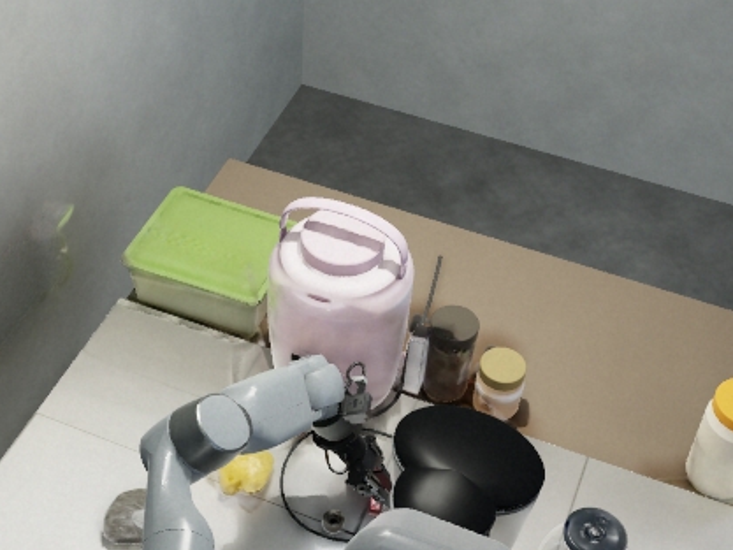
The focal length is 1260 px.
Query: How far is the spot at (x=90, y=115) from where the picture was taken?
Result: approx. 2.84m
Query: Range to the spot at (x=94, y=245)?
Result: approx. 3.07m
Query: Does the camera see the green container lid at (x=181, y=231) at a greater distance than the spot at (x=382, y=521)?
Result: yes
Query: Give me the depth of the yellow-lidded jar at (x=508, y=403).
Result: approx. 2.20m
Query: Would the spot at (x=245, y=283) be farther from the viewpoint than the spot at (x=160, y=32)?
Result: no
